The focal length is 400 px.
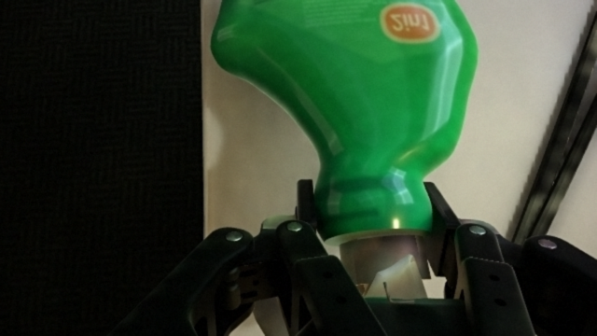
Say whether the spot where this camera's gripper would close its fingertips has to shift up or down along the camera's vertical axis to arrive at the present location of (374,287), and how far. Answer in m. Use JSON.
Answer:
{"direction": "down", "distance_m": 0.026}

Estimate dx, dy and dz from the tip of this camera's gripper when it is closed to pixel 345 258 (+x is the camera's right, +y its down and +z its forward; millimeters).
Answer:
(-11, 19, -29)

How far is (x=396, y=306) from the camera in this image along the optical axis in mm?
97

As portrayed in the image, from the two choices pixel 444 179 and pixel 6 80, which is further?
pixel 6 80

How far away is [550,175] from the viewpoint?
0.230 m

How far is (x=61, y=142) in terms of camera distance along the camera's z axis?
4.006 ft

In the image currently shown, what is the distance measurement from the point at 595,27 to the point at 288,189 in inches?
8.80

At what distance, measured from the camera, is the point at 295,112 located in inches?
6.38

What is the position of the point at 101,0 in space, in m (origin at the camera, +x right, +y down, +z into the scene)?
(-0.668, -0.567, 1.354)

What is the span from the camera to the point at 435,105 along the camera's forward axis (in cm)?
14.5

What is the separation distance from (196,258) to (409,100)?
9.1cm

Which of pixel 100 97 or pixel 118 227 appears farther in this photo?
pixel 100 97

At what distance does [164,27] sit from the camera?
1327 millimetres

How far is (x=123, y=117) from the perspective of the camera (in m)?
1.243

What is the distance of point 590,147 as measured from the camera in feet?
0.796

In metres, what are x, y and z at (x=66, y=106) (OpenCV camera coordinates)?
(-0.726, -0.191, 1.252)

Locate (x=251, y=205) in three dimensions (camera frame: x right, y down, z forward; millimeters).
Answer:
(-27, 22, 230)

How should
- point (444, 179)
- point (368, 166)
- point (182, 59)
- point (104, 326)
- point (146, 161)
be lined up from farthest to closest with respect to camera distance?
point (182, 59)
point (146, 161)
point (104, 326)
point (444, 179)
point (368, 166)

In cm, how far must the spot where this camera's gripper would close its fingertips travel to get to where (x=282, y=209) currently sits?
6.9

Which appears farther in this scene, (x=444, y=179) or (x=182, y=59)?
(x=182, y=59)

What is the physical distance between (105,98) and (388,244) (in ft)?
4.313

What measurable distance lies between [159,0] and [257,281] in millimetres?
1446

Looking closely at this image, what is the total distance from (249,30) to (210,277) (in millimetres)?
103

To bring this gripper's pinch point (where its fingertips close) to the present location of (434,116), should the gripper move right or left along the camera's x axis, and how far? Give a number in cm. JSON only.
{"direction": "right", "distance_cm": 2.1}

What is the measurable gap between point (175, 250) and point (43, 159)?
501 millimetres

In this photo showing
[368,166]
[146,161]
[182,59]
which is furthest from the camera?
[182,59]

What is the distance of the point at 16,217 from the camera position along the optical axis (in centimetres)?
116.1
